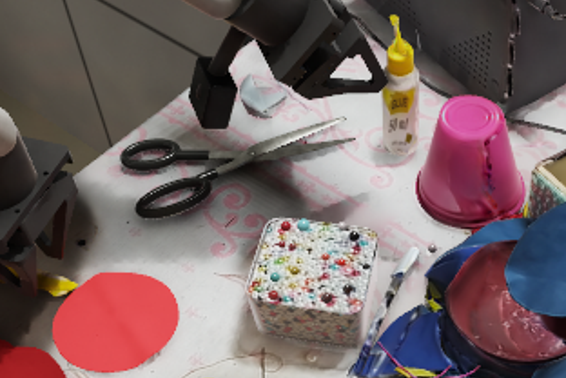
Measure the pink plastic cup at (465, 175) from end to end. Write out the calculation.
True size ≈ 10.8 cm
Edge pixels: (444, 103), (481, 227)
Size in the image = √((481 - 444)² + (227 - 103)²) = 129 px
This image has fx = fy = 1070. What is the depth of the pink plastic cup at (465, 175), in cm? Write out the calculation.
Distance = focal length × true size / size in the image = 1070 × 10.8 / 129 = 89.6 cm
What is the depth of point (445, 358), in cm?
81.5
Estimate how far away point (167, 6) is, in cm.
156.5
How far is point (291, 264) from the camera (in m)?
0.830
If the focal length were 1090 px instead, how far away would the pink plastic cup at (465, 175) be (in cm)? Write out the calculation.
Distance = focal length × true size / size in the image = 1090 × 10.8 / 129 = 91.3 cm
